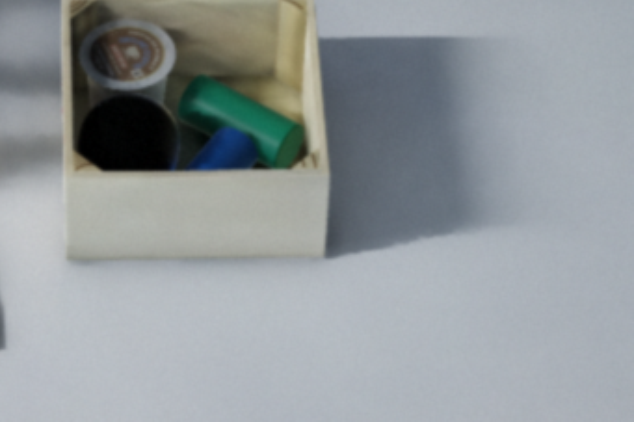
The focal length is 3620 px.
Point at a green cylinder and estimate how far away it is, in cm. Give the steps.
Location: (268, 129)
Opposite edges: (183, 92), (298, 152)
Apparent size = sqrt((298 - 183)**2 + (152 - 92)**2) = 130 px
Real size ~ 6.7 cm
Distance = focal length * real size / apparent size = 3620 * 6.7 / 130 = 186.6 cm
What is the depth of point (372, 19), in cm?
196.3
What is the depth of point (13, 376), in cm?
178.3
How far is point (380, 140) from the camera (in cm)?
190.0
